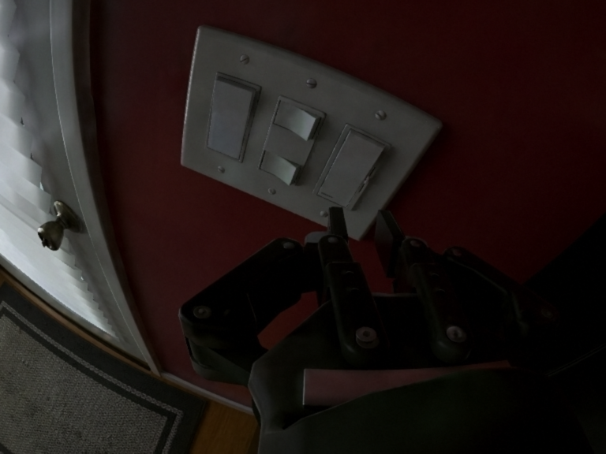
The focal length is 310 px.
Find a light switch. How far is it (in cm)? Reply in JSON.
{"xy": [368, 151], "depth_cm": 19.1}
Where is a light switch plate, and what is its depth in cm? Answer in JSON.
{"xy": [343, 92], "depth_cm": 17.3}
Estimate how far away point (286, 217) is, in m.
0.27
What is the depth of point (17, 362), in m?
0.79
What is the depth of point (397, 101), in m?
0.17
